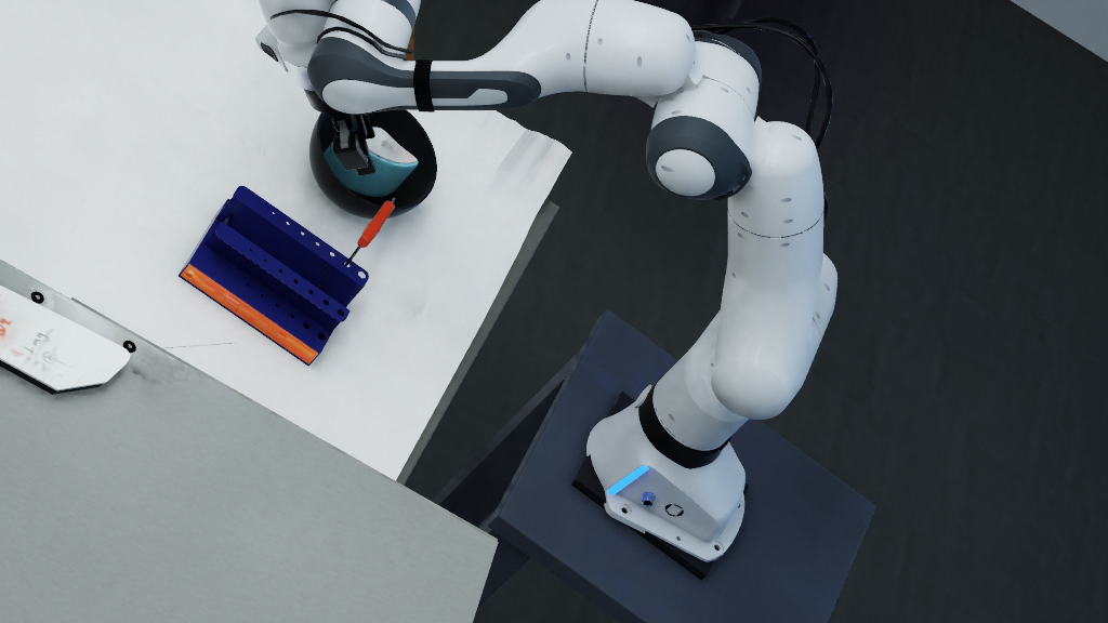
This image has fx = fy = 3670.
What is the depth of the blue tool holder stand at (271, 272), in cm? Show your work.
Physical size ≈ 20.1 cm
Edge pixels: (207, 228), (342, 321)
Size in pixels = √((342 - 207)² + (321 - 228)²) = 164 px
Depth = focal length · physical size / size in pixels = 3670 · 20.1 / 164 = 449.8 cm
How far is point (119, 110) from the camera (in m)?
4.420
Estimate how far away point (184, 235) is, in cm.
436.9
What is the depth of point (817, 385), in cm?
601.5
